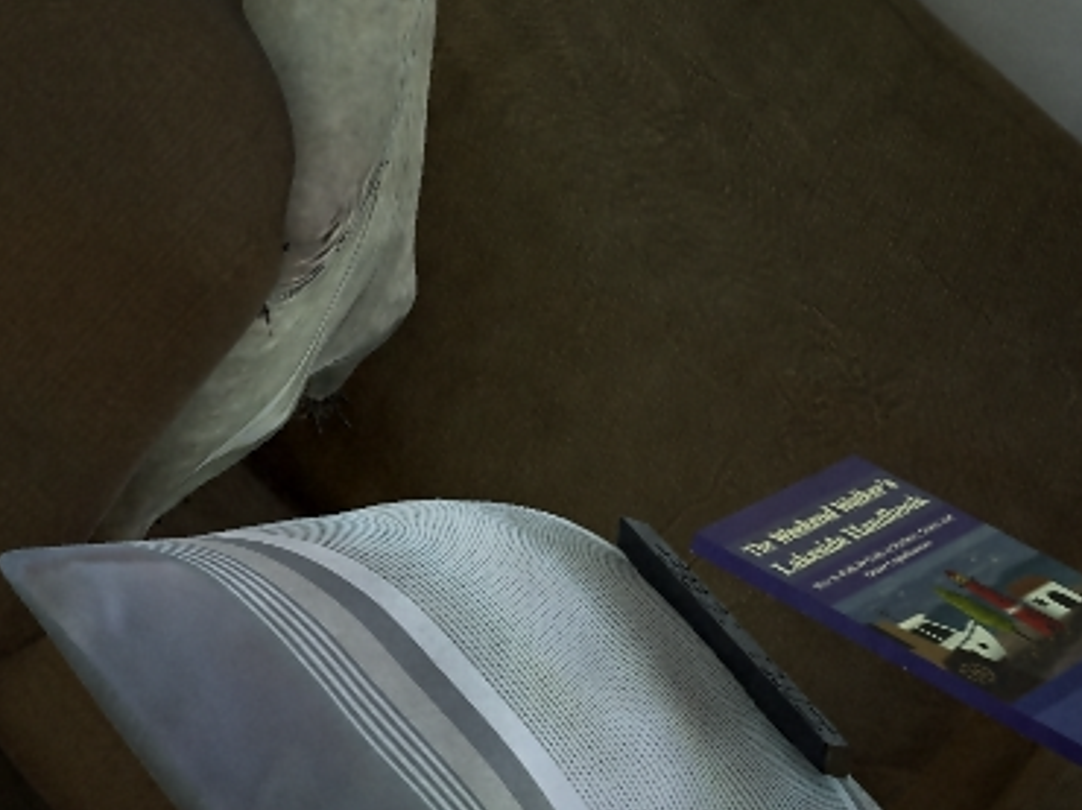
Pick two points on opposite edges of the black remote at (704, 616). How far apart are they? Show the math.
Real span ≈ 18.2 cm
Edges: (620, 523), (847, 774)
Span in pixels = sqrt((847 - 620)^2 + (774 - 523)^2) = 338 px
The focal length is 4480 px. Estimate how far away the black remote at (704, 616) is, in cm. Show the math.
Distance = focal length * real span / span in pixels = 4480 * 18.2 / 338 = 241.2 cm
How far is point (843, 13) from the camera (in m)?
2.783
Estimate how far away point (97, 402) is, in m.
2.197
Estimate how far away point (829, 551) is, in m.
2.244
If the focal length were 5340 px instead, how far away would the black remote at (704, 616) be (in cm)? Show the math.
Distance = focal length * real span / span in pixels = 5340 * 18.2 / 338 = 287.5 cm
